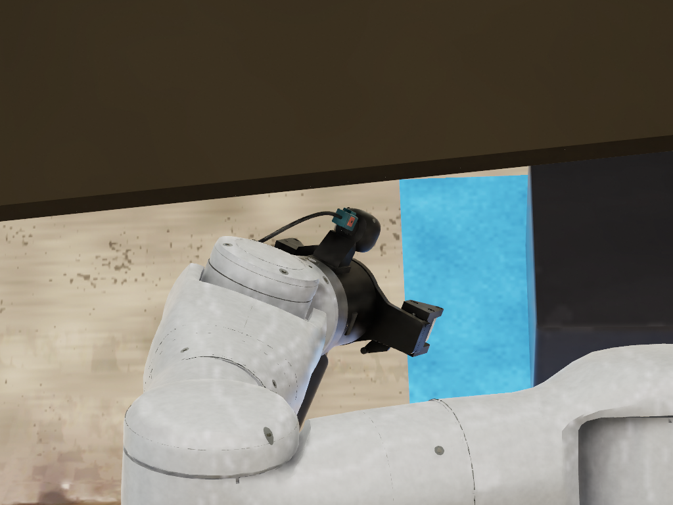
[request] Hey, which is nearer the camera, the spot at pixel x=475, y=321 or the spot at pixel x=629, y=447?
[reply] spot at pixel x=629, y=447
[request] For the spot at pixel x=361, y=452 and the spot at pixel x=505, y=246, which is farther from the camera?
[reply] spot at pixel x=505, y=246
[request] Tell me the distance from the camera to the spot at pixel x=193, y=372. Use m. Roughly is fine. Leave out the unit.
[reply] 1.6
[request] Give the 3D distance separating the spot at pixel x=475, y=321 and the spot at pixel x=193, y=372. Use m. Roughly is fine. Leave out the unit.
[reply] 0.7
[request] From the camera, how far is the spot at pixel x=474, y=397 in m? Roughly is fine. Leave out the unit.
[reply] 1.5
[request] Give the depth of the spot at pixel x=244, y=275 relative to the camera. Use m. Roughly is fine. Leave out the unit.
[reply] 1.8
